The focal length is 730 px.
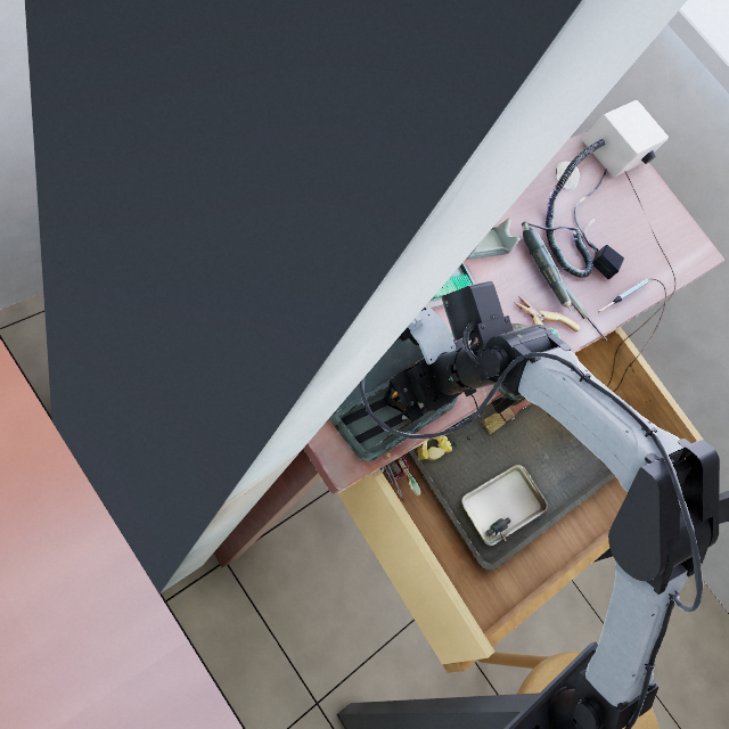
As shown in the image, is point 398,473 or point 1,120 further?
point 1,120

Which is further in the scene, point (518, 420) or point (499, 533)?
point (518, 420)

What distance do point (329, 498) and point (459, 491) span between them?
758 millimetres

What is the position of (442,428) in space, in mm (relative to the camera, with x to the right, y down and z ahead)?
(118, 97, 1095)

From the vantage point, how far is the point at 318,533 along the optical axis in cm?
189.5

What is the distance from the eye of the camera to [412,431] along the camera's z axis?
41.72 inches

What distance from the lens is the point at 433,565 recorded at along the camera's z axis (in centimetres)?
103.2

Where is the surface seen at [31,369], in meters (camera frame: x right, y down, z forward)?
(-0.834, 0.013, 1.816)

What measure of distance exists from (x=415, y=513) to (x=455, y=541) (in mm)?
82

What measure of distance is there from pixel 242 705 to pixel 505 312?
1.10 m

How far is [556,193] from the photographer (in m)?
1.35

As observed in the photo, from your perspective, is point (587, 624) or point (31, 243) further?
point (587, 624)

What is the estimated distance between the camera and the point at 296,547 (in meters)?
1.86

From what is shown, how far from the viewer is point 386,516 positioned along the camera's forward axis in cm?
107.6

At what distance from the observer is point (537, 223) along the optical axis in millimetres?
1352

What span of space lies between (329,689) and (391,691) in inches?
6.27

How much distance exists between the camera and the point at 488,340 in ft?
2.89
